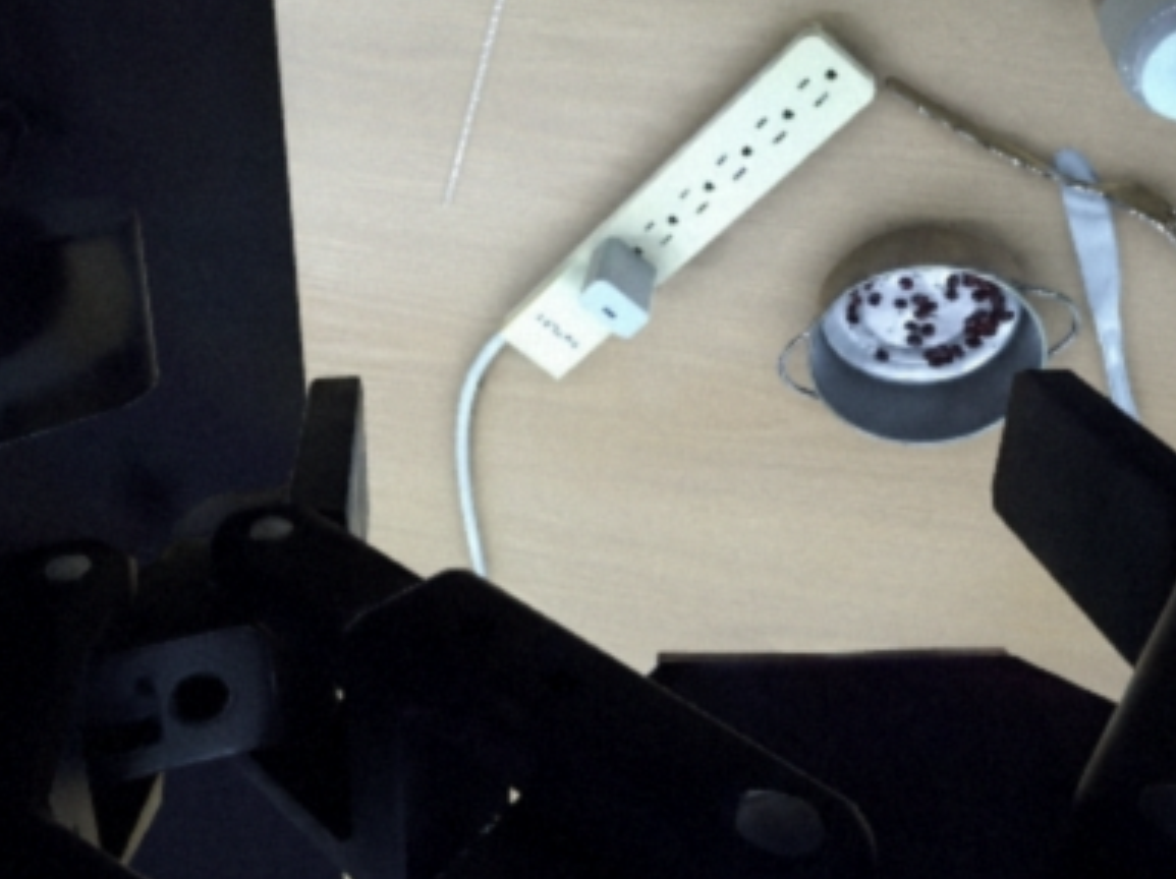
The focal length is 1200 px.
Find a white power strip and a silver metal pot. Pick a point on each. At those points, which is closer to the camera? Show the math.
White power strip: pixel (749, 163), depth ≈ 63.6 cm
Silver metal pot: pixel (899, 407), depth ≈ 70.2 cm
Comparison: 63.6 < 70.2
Closer to the camera: white power strip
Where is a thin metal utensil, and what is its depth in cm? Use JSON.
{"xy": [1128, 193], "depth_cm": 60.8}
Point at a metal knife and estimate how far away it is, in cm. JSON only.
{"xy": [1104, 245], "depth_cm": 63.8}
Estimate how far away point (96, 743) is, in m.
0.11
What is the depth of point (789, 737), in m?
0.09
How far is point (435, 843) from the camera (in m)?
0.10
